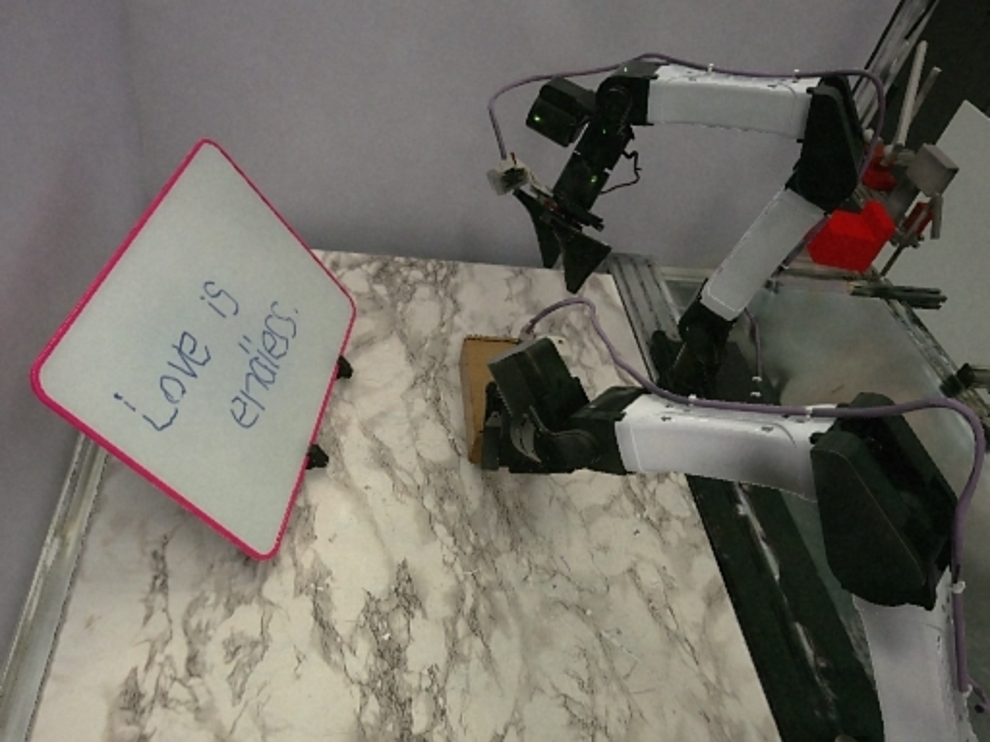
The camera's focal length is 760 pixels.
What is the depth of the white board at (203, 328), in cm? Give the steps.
Real size ≈ 29.9 cm
Edges: (110, 259), (322, 415)
Size in pixels = sqrt((322 - 110)^2 + (415 - 259)^2) = 263 px
Depth = focal length * real size / size in pixels = 760 * 29.9 / 263 = 86.4 cm
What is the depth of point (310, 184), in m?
1.166
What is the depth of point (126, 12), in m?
0.952
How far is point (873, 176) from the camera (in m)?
1.616
